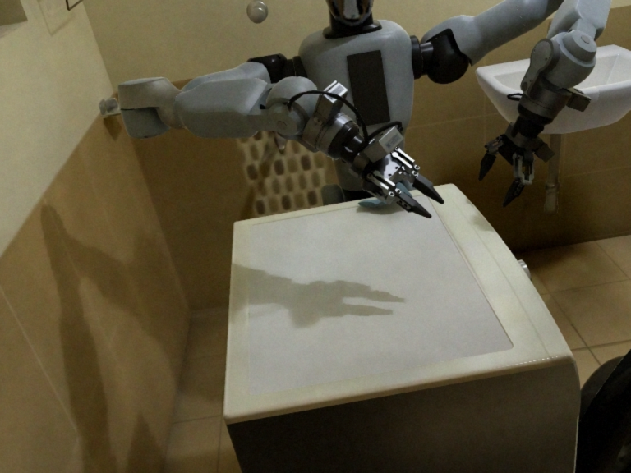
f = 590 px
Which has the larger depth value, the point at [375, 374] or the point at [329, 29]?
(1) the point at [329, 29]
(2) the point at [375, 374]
(1) the point at [329, 29]
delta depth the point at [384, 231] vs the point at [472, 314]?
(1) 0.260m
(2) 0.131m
(1) 0.260m
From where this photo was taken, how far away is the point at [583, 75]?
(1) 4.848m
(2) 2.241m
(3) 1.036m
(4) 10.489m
(3) 1.036m
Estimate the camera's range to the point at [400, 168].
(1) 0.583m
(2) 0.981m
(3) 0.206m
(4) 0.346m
(2) 0.981m
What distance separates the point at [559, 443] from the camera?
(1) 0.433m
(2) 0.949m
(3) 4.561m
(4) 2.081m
(2) 0.949m
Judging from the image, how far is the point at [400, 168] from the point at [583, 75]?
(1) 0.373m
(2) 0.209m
(1) 0.373m
